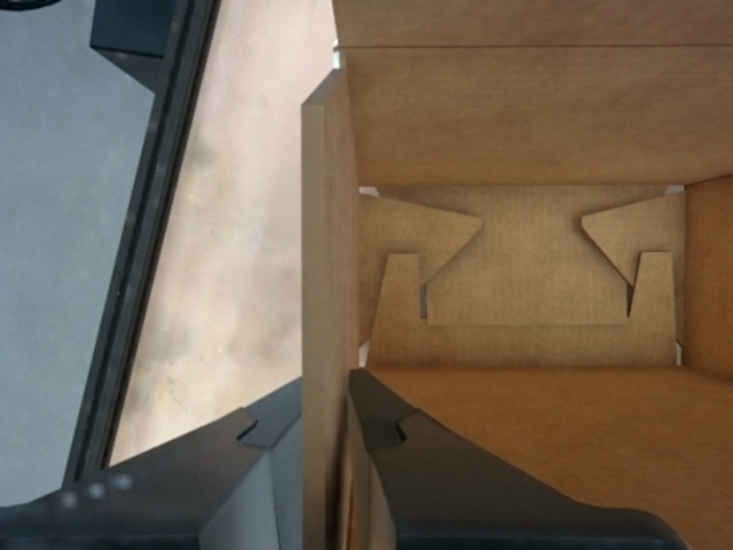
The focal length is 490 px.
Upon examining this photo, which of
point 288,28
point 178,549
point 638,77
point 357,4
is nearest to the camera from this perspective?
point 178,549

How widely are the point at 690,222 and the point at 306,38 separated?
10.61 inches

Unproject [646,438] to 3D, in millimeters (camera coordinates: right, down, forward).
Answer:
(102, 59, 178)

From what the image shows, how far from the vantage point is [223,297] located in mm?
336

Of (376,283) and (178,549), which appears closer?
(178,549)

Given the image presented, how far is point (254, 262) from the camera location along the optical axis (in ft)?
1.10

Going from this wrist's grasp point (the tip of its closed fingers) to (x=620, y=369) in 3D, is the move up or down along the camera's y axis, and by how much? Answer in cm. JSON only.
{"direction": "down", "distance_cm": 3.0}

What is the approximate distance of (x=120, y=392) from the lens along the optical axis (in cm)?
33.4

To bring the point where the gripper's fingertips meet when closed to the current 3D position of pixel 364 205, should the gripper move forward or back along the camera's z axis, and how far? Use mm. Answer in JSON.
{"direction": "forward", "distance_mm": 179}

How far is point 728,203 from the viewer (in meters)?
0.26

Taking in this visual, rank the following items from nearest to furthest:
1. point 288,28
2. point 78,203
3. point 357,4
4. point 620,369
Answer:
point 357,4 < point 620,369 < point 288,28 < point 78,203

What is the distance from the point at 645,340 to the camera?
29.6 cm

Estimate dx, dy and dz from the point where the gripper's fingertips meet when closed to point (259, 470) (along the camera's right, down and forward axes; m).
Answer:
(-0.007, -0.002, -0.058)

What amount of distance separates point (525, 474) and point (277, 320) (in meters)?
0.29

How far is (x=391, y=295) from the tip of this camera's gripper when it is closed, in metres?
0.17

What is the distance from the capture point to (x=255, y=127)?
333 mm

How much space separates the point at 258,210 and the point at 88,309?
1.08m

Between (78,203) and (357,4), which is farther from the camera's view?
(78,203)

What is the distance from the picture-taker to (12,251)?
1.22m

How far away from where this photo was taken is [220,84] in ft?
1.10

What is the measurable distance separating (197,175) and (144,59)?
1.324ft

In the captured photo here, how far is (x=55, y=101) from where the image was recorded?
3.970 feet

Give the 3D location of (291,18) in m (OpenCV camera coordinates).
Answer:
(-0.051, -0.173, 0.331)

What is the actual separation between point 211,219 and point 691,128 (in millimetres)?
275

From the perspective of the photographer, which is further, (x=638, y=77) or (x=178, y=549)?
(x=638, y=77)

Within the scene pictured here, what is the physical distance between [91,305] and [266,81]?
1.09 m

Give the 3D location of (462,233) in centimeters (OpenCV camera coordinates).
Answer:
(5.5, -2.4, 28.4)
